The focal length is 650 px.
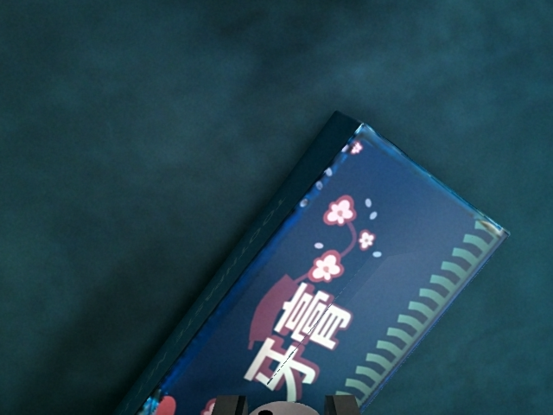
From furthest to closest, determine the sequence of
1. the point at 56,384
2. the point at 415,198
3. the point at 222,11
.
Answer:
the point at 56,384
the point at 222,11
the point at 415,198

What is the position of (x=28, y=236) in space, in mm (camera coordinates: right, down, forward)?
(-77, 9, 200)

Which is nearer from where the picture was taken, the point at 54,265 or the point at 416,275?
the point at 416,275

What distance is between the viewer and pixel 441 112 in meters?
0.20

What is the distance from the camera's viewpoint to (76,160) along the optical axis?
196mm

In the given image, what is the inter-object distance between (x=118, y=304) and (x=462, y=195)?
11.7cm

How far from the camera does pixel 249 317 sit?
17.4 centimetres

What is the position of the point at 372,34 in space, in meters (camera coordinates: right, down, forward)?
(0.029, -0.052, 0.195)

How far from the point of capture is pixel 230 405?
0.14 metres

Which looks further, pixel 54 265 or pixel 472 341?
pixel 472 341

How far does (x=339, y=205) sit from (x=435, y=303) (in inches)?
1.57

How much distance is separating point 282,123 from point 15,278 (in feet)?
0.32

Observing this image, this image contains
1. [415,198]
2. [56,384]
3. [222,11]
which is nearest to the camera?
[415,198]

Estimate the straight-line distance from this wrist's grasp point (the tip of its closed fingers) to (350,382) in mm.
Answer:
41

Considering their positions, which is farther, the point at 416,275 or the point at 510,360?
the point at 510,360

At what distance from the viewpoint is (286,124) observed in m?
0.20

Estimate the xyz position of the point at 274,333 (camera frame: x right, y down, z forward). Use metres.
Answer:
(-0.001, 0.034, 0.176)

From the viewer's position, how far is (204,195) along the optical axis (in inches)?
7.98

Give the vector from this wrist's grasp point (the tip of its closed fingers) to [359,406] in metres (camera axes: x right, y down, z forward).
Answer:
(0.022, 0.002, 0.038)

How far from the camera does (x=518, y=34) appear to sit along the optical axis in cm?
20.0

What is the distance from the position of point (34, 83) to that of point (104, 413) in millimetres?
110

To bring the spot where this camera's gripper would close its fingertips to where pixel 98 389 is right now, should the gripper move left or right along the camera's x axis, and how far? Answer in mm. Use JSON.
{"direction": "left", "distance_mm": 61}

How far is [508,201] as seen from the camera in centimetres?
21.3

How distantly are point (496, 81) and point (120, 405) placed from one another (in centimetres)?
15.8

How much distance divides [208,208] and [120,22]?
6.1cm

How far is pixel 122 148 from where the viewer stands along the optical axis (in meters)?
0.20
